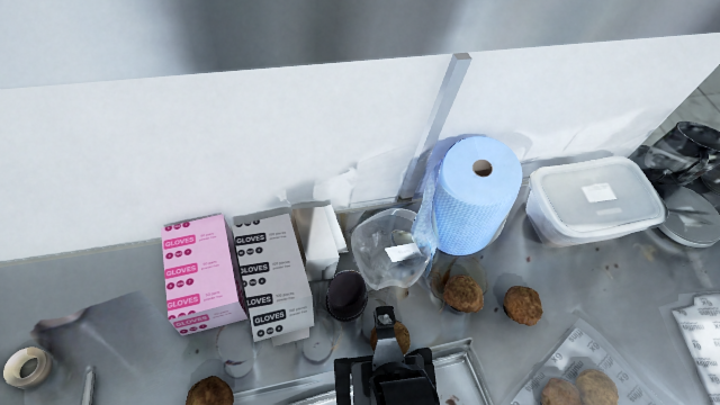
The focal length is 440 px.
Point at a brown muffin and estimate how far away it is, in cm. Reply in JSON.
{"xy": [455, 288], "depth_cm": 83.1}
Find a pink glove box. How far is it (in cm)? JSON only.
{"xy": [212, 285], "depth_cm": 78.2}
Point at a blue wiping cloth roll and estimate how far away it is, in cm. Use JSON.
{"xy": [488, 188], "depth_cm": 78.5}
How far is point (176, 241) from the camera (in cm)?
83.1
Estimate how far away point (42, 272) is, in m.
0.825
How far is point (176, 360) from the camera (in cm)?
76.5
